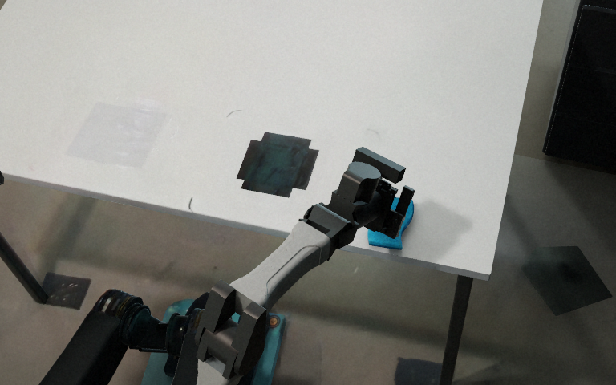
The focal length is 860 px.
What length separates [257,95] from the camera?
191.3cm

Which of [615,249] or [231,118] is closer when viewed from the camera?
[231,118]

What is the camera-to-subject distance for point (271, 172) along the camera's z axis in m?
1.79

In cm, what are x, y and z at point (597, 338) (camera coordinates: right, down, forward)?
(78.2, 39.5, 231.9)

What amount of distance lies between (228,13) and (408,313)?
3.155 feet

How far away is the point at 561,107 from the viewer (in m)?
2.43

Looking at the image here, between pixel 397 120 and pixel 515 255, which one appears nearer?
pixel 397 120

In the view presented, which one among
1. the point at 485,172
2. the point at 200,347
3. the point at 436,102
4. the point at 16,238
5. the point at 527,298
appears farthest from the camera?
the point at 16,238

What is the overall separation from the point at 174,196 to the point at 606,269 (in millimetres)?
1318

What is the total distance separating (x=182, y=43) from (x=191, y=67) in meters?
0.08

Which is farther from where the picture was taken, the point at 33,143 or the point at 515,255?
the point at 515,255

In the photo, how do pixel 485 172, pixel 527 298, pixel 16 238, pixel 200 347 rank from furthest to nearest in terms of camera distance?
pixel 16 238, pixel 527 298, pixel 485 172, pixel 200 347

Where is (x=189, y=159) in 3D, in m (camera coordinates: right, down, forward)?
(-0.251, -0.071, 1.826)

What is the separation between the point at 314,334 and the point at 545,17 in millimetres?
1434

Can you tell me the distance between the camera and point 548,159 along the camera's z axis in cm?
266.3

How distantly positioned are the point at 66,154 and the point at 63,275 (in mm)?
794

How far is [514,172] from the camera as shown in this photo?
2.64 metres

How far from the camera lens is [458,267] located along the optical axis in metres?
1.63

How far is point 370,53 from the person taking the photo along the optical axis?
196.0 centimetres

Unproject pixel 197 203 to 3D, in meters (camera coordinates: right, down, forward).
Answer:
(-0.226, 0.022, 1.760)

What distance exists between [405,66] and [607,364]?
3.272ft

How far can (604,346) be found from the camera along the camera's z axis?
2.31 meters

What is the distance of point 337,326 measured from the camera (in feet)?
7.86
